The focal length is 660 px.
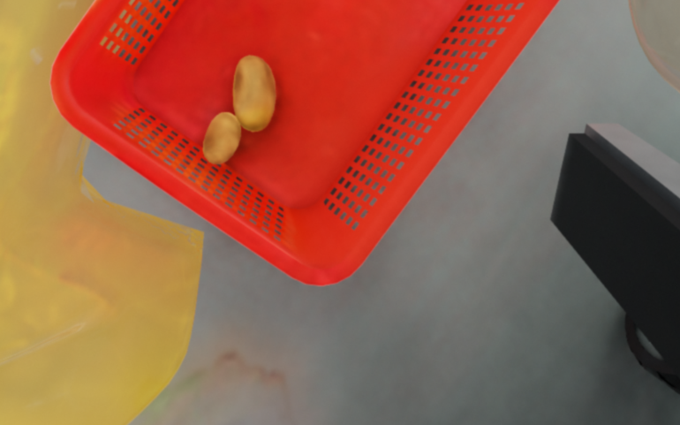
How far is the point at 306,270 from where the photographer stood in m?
0.440

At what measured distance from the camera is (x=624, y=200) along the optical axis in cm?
7.0

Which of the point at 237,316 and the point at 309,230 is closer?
the point at 309,230

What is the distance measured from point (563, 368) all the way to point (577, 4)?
308 millimetres

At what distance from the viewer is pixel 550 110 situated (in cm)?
55.6

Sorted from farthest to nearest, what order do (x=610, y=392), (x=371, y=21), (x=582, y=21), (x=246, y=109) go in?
(x=610, y=392) > (x=582, y=21) > (x=371, y=21) > (x=246, y=109)

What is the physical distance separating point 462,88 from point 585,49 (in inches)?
6.35

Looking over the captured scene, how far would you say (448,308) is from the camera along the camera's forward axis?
0.565 meters

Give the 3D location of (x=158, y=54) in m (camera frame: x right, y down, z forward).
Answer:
(-0.137, -0.119, 0.493)

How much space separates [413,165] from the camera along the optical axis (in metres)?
0.446

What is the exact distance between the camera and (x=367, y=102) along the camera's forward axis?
52.6cm

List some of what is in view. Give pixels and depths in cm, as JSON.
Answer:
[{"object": "red plastic basket", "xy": [331, 26], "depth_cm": 51.2}]

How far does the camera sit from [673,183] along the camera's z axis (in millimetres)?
69

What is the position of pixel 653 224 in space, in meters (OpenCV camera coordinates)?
(0.030, 0.001, 0.066)

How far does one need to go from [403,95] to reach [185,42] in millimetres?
176

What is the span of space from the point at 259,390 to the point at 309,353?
0.051 meters

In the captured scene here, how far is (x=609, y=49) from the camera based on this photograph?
1.828ft

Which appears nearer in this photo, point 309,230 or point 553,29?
point 309,230
